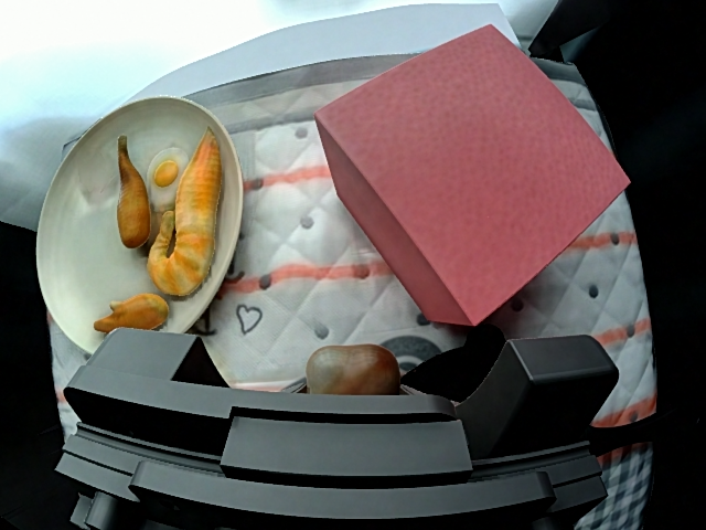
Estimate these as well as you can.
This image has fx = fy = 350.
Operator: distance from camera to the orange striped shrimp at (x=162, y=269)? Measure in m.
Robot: 0.201m
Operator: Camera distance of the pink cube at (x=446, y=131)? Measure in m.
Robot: 0.122m
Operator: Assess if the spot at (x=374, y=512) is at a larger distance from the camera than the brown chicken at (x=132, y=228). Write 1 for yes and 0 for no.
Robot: 0
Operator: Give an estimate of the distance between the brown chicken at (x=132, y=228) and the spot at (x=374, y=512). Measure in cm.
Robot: 23.2cm
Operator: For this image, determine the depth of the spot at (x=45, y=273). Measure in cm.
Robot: 20.4cm
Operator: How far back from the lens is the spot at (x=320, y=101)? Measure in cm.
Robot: 23.3cm
